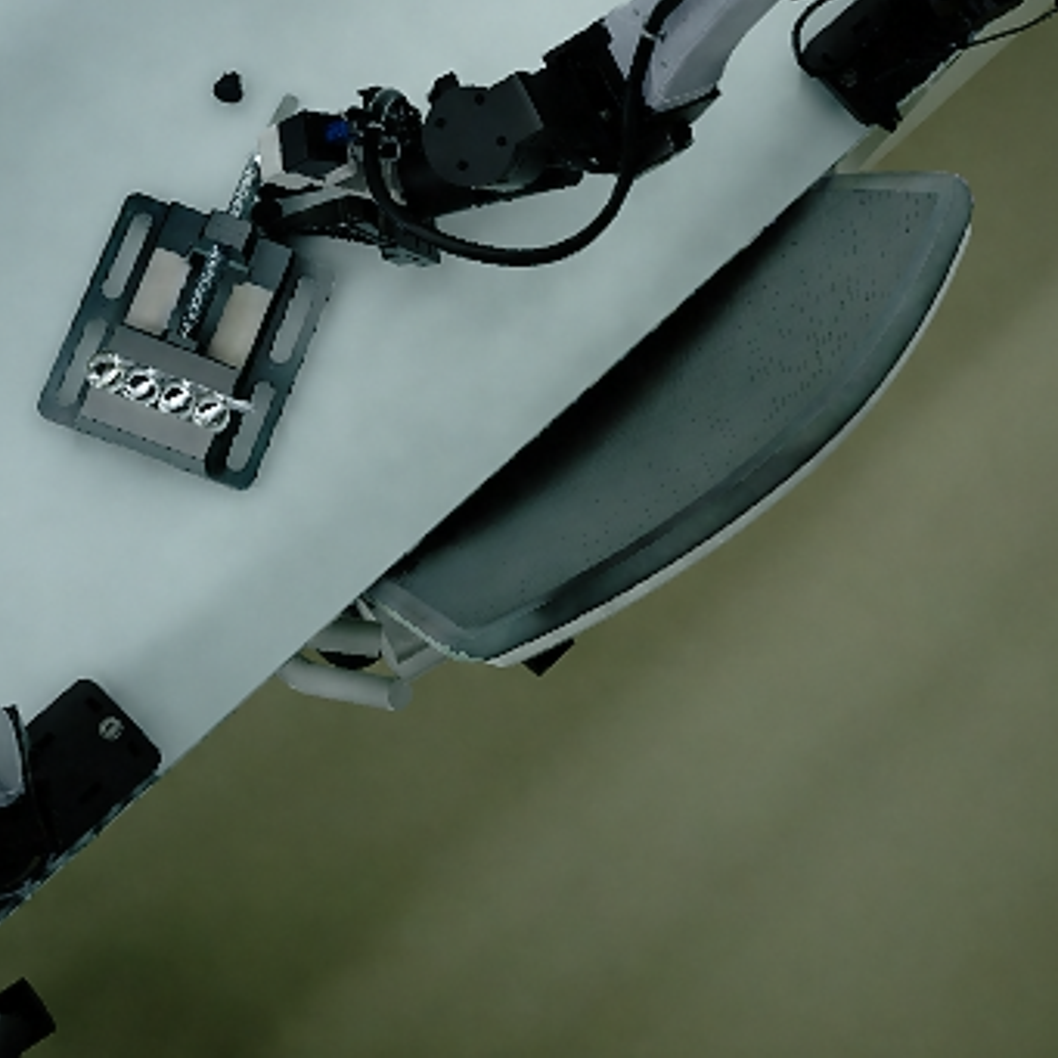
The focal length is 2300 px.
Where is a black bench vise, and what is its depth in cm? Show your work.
Pixel: (215, 240)
Opposite edges: (99, 262), (306, 347)
Size in the image = sqrt((306 - 99)^2 + (347 - 262)^2) = 224 px
True size: about 13.4 cm
Depth = focal length * true size / size in the image = 2300 * 13.4 / 224 = 137.6 cm
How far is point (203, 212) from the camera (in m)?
1.435
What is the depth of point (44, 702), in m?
1.364
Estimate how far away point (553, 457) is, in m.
1.497
